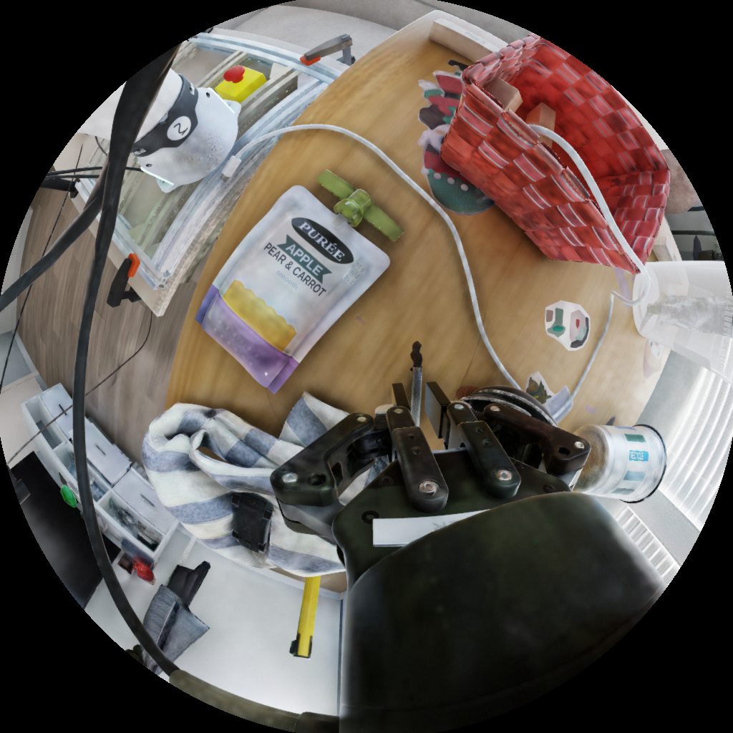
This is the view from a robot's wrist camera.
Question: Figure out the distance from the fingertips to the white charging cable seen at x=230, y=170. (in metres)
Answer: Around 0.209 m, I'd say.

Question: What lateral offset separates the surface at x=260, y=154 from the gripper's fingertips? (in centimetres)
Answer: Roughly 20.5 cm to the left.

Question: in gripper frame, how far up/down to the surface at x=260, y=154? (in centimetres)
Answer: You'd move 31.2 cm up.

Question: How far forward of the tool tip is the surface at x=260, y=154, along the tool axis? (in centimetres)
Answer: Around 23.3 cm forward.

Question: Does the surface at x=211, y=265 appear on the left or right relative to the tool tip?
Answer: left

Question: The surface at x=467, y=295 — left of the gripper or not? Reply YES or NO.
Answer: NO

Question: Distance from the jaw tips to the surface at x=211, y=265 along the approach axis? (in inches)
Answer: Something like 0.4 in.

